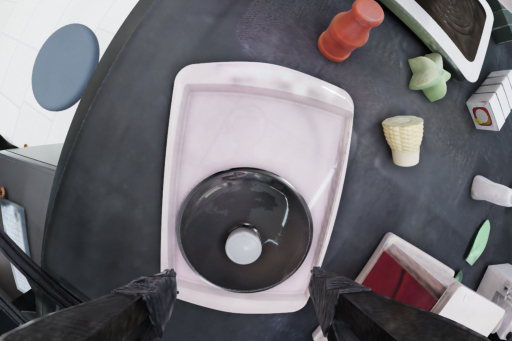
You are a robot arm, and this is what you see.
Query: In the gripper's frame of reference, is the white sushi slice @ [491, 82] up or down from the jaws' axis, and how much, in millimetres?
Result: Up by 135 mm
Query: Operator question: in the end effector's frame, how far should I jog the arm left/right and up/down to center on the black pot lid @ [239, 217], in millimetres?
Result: Left by 4 mm; down by 18 mm
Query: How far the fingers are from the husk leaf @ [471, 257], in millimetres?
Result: Roughly 338 mm
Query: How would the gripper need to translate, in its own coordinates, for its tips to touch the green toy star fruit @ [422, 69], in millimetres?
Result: Right by 165 mm; up by 118 mm; forward by 110 mm
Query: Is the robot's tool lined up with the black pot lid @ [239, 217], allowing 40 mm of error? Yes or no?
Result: Yes
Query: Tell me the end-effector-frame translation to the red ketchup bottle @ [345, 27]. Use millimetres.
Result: Right by 68 mm; up by 128 mm; forward by 76 mm
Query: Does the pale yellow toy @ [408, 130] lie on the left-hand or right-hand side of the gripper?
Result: Right
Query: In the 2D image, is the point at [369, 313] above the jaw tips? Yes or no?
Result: No
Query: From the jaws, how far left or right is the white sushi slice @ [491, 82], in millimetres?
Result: Right by 291 mm
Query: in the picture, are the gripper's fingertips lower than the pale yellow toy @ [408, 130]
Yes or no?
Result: Yes
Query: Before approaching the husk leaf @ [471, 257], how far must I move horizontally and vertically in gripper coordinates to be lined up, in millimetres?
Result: Right by 311 mm; down by 94 mm
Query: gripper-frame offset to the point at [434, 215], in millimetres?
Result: Right by 210 mm; down by 31 mm; forward by 107 mm
